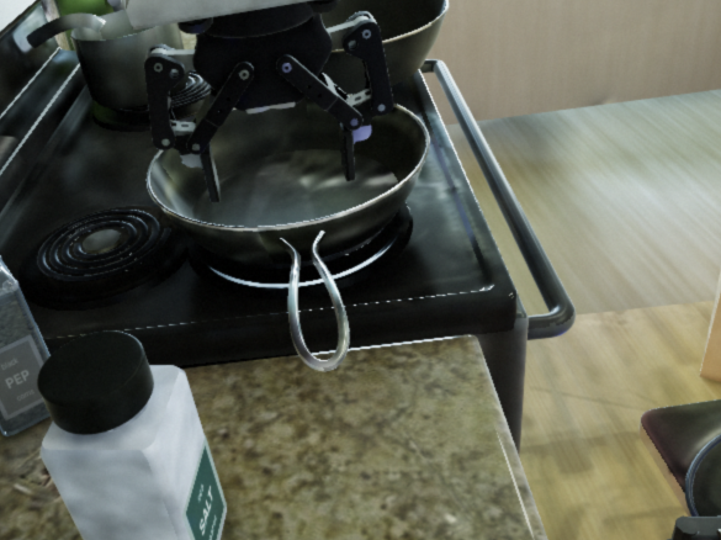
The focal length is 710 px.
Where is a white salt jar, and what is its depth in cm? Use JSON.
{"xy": [171, 490], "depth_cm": 38.6}
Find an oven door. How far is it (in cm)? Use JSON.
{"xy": [509, 356], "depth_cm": 62.8}
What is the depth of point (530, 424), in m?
1.63
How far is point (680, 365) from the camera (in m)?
1.71
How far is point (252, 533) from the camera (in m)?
0.47
